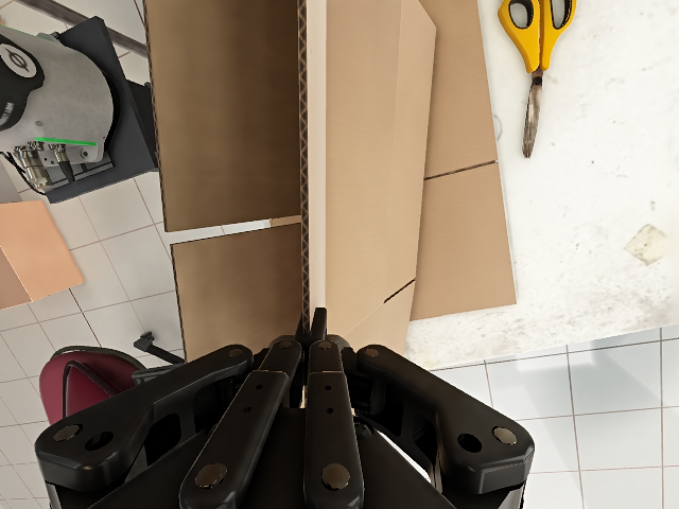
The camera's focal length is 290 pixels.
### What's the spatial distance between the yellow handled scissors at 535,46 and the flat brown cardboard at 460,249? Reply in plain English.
roughly 0.269 m

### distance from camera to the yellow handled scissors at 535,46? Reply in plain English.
Its depth is about 0.359 m.

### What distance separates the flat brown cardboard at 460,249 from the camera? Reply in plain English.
The depth is 0.439 m.

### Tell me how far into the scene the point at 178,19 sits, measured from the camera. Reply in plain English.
Maybe 0.127 m.

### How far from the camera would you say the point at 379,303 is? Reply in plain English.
The depth is 0.348 m.

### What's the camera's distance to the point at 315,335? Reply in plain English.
I'd estimate 0.127 m.

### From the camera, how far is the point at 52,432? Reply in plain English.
About 0.074 m.

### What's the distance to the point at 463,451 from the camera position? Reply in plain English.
I'd say 0.069 m.

